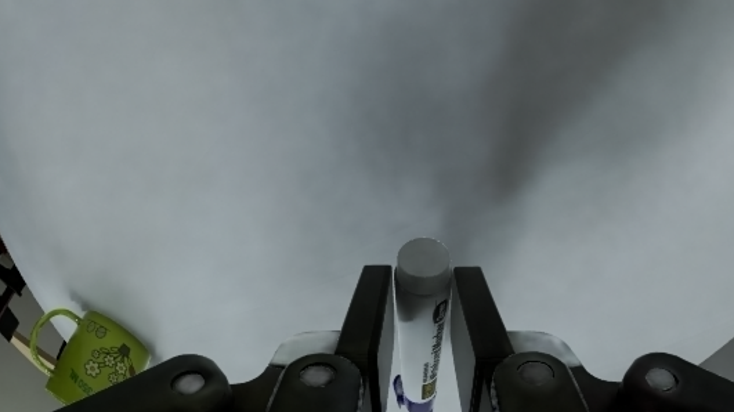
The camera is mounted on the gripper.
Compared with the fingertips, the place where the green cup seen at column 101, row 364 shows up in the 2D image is lower.
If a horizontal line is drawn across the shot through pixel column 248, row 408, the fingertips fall above it.
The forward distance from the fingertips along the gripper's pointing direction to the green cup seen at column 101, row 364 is 6.7 centimetres.
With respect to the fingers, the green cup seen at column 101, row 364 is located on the left.
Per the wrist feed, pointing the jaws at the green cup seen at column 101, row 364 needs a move down.
